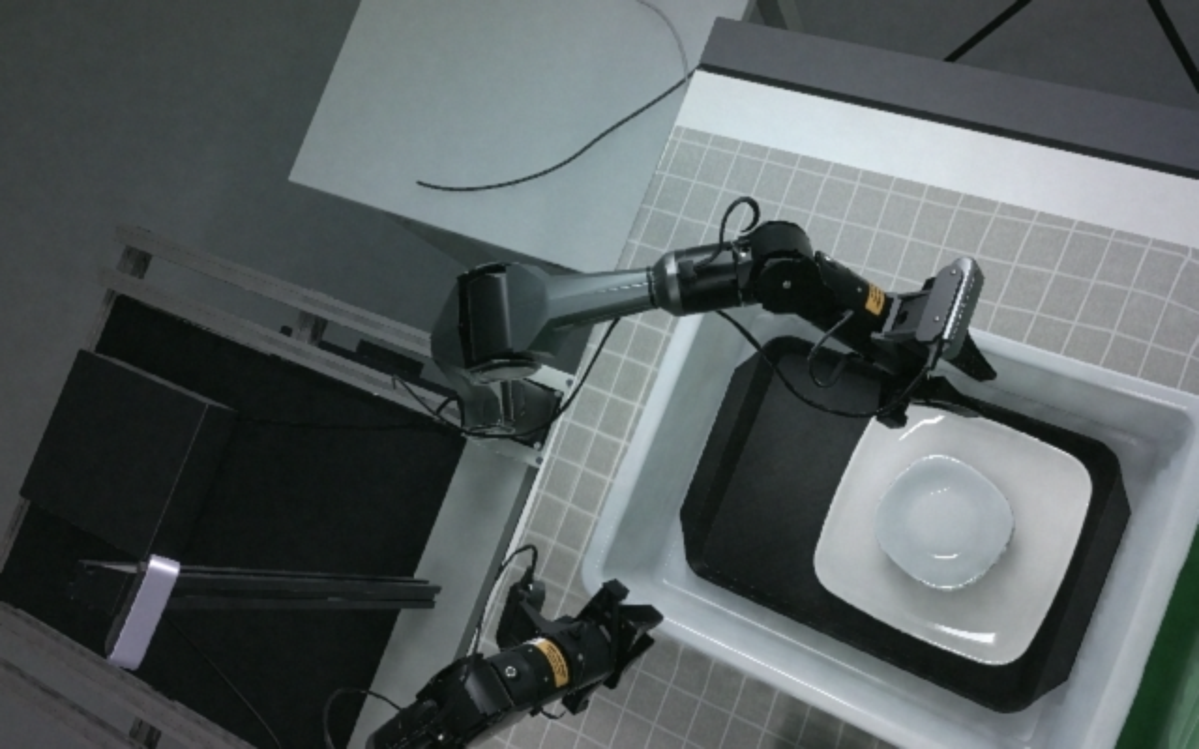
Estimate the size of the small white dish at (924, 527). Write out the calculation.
Actual span ≈ 12.6 cm
Edge pixels: (897, 476), (988, 568)
Span in the image = √((988 - 897)² + (568 - 476)²) = 129 px
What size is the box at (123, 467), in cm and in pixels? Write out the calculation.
Actual span ≈ 23.6 cm
Edge pixels: (95, 535), (161, 378)
Span in the image = √((161 - 95)² + (535 - 378)²) = 170 px
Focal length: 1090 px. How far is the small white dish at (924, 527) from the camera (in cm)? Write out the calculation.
Depth = focal length × actual span / span in the image = 1090 × 12.6 / 129 = 106.5 cm
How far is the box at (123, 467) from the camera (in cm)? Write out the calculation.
Depth = focal length × actual span / span in the image = 1090 × 23.6 / 170 = 151.3 cm
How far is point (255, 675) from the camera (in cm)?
147.7
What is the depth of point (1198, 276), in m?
1.136
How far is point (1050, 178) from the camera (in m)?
1.207
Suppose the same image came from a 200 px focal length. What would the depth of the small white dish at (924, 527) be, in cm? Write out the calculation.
Depth = focal length × actual span / span in the image = 200 × 12.6 / 129 = 19.5 cm
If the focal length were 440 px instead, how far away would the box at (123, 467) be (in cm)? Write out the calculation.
Depth = focal length × actual span / span in the image = 440 × 23.6 / 170 = 61.1 cm
